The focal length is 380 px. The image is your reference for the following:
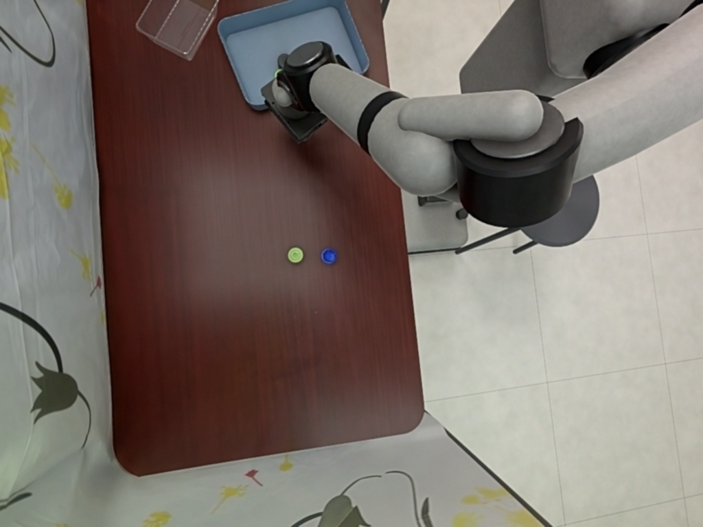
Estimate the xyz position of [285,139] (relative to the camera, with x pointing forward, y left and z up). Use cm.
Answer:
(79.8, 13.7, 25.9)

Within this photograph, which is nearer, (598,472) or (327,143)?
(327,143)

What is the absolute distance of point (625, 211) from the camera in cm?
176.6

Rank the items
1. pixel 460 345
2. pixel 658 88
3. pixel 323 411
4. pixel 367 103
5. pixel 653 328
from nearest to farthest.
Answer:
pixel 658 88
pixel 367 103
pixel 323 411
pixel 460 345
pixel 653 328

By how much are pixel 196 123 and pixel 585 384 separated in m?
1.817

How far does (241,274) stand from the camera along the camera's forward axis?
76.7cm

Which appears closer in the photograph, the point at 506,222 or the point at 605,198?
the point at 506,222

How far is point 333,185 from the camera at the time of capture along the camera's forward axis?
80.8 cm

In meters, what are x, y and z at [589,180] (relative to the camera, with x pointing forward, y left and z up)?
(1.223, -0.762, 0.265)

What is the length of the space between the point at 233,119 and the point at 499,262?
50.15 inches

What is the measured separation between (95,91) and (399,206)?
646 mm

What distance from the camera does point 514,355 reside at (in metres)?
1.637

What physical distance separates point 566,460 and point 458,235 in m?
1.112

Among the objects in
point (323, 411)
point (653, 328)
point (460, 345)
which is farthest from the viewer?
point (653, 328)

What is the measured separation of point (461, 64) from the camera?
168.6 cm

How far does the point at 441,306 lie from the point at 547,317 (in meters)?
0.491

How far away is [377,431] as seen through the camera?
0.789m

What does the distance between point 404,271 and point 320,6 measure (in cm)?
59.6

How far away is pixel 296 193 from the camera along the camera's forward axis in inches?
31.28

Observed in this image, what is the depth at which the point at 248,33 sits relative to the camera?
798 mm

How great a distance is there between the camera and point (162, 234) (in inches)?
29.49

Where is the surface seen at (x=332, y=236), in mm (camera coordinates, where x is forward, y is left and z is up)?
(801, 40, 57)

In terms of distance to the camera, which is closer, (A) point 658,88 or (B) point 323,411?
(A) point 658,88
